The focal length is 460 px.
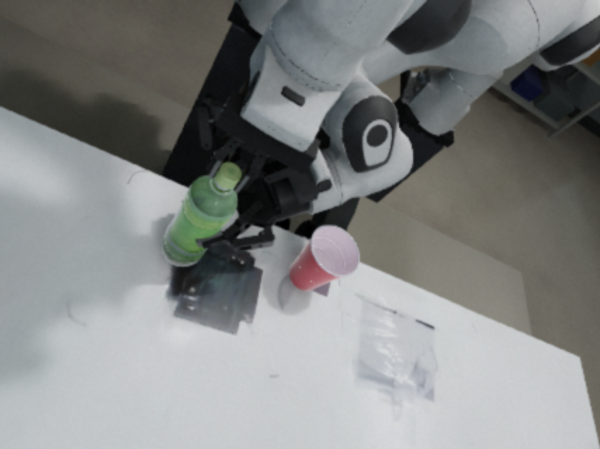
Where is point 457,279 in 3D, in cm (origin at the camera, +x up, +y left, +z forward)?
(-26.9, -76.4, 220.6)

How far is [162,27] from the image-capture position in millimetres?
2041

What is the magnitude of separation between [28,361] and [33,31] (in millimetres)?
1571

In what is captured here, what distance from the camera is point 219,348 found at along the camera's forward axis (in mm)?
689

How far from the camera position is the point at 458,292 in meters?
2.17

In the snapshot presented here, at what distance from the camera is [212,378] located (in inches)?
26.13

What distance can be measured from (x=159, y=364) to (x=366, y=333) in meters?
0.37

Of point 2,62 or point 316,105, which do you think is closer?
point 316,105

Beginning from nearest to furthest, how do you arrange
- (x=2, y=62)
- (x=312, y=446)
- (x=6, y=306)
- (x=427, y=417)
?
(x=6, y=306)
(x=312, y=446)
(x=427, y=417)
(x=2, y=62)

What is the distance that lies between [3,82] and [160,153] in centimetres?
53.8

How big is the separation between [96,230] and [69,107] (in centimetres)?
115.4

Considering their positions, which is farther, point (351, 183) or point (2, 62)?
point (2, 62)

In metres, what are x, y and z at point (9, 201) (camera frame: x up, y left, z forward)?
(0.032, 0.399, 0.645)

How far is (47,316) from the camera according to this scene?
60.1 centimetres

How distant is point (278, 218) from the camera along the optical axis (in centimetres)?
66.4

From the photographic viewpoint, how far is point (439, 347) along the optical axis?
2.962ft

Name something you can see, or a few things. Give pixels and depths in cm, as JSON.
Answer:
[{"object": "red cup", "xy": [315, 270], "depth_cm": 73.1}, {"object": "green bottle", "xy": [188, 225], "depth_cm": 61.6}]

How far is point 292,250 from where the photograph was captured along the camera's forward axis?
33.12 inches
